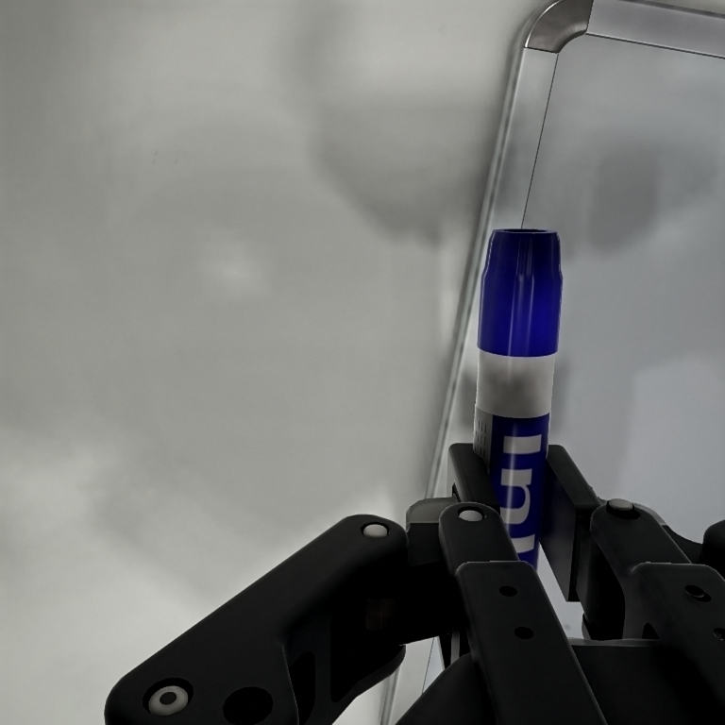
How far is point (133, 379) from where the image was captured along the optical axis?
0.836 feet

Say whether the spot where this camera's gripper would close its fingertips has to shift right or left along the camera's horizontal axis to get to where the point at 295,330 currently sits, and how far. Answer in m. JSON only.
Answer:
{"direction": "left", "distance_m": 0.062}

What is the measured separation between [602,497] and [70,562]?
220 millimetres

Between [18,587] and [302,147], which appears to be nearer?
[302,147]

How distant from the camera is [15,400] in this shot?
0.844 feet

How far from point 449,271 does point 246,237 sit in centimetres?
7.6

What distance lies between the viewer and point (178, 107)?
23.0 cm

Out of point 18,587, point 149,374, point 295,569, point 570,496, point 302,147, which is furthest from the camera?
point 18,587

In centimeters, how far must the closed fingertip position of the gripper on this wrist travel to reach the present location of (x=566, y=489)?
3.1

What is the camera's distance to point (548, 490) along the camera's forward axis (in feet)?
0.495

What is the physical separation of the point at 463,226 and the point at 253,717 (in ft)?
0.627

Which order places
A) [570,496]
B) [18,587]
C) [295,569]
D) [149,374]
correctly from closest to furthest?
[295,569], [570,496], [149,374], [18,587]

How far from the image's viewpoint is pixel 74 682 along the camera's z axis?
0.290 m

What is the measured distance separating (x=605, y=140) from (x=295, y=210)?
0.110m

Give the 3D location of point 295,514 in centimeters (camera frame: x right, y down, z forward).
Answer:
(-2.8, 6.3, 26.9)

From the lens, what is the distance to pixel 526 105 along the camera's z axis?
0.216 metres

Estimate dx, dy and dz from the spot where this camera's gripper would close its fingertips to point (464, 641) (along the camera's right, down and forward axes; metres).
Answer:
(-0.021, 0.012, -0.070)

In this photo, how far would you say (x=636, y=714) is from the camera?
0.079 metres

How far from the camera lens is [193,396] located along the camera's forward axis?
256 millimetres

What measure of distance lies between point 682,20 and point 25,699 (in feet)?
1.229

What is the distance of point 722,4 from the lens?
0.220m

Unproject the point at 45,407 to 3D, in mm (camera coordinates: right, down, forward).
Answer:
(-126, 18, 258)

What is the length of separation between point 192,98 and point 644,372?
191mm

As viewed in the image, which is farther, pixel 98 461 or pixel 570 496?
pixel 98 461

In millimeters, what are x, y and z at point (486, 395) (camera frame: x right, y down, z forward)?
(29, 8, 150)

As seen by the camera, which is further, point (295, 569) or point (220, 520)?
point (220, 520)

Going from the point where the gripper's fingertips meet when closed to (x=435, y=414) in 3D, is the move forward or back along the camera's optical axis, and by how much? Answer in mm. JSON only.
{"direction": "forward", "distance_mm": 89}
